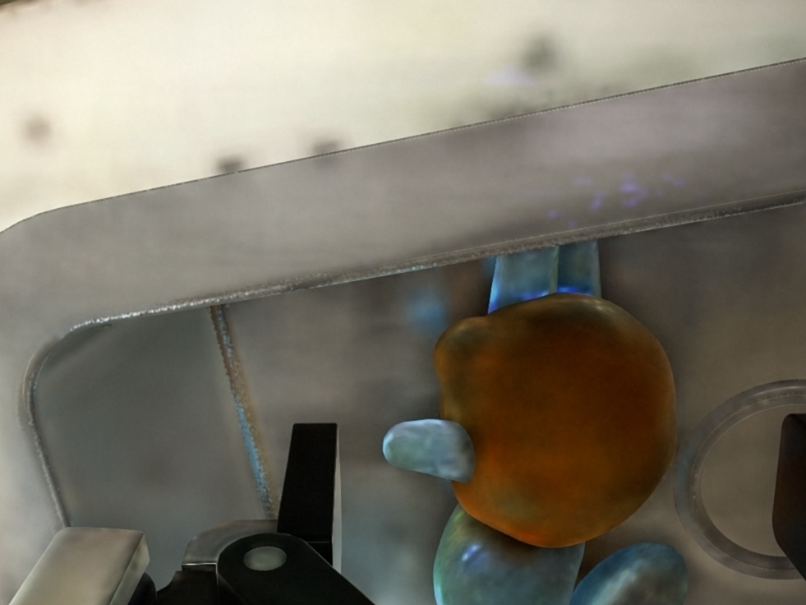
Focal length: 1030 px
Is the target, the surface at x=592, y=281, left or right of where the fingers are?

right

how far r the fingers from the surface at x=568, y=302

25 millimeters

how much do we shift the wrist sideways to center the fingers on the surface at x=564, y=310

right by 3 millimeters

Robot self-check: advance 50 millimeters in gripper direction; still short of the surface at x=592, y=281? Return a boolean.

false

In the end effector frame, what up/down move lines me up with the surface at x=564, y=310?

up by 20 millimeters

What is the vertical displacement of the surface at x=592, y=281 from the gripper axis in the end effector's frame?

up by 20 millimeters

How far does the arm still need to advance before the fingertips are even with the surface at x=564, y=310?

11 millimeters

